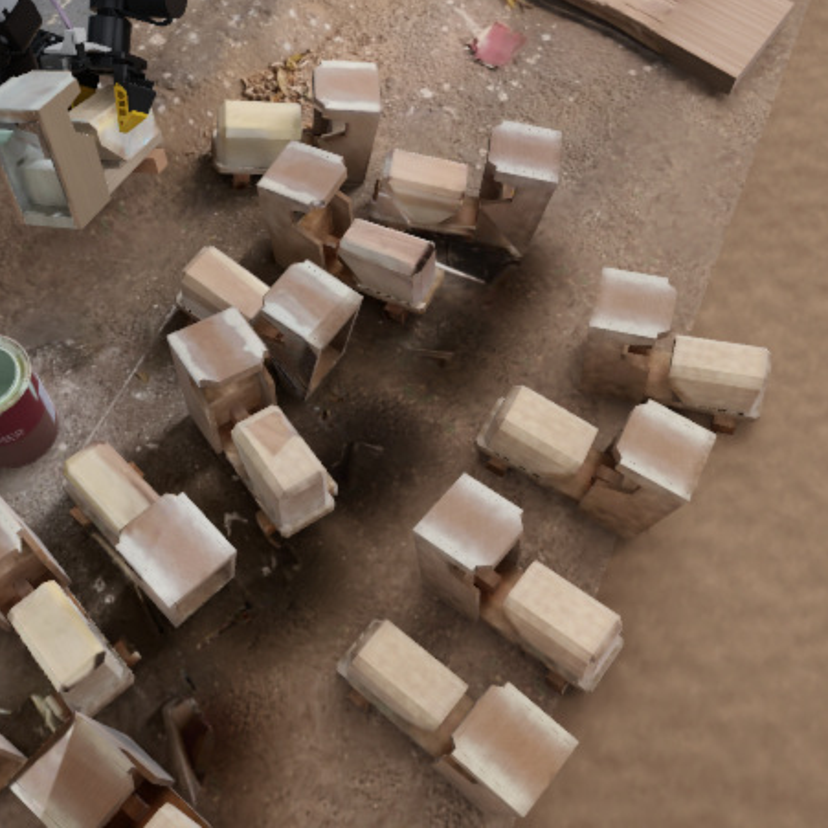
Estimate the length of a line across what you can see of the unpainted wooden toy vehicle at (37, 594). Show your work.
True size ≈ 9.5 cm
Edge pixels: (0, 626), (65, 572)
Size in pixels = √((65 - 0)² + (626 - 572)²) = 85 px
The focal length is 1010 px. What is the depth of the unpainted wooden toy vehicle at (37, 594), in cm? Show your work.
Depth = focal length × true size / size in pixels = 1010 × 9.5 / 85 = 112.9 cm
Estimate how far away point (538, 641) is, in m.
1.176
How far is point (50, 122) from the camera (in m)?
1.199
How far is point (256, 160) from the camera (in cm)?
152.6
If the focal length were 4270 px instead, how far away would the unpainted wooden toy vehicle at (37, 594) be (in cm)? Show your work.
Depth = focal length × true size / size in pixels = 4270 × 9.5 / 85 = 477.2 cm
